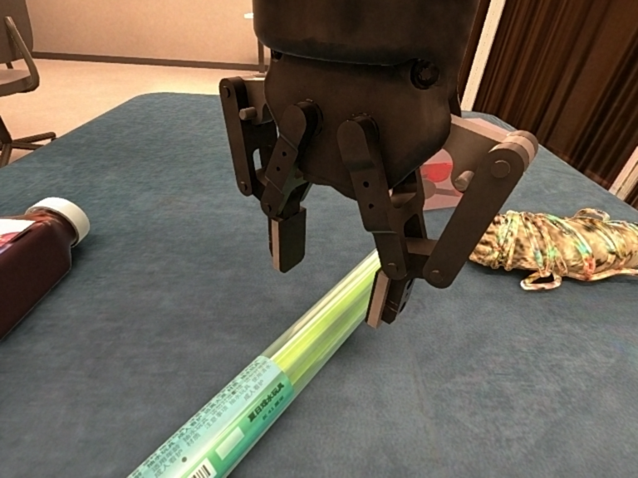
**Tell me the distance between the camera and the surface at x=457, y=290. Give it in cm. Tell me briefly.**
I'd estimate 25.9cm.

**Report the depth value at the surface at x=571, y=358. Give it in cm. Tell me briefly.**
Its depth is about 21.3cm.

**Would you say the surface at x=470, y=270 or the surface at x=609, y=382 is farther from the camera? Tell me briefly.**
Probably the surface at x=470, y=270.

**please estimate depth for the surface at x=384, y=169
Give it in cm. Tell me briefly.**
Looks like 12.4cm.

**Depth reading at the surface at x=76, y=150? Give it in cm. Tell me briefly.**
Somewhere near 43.7cm.

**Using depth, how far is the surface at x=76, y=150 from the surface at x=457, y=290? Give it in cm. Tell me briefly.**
They're about 48.8cm apart.

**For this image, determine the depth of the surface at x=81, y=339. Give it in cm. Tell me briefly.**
20.5cm or so.

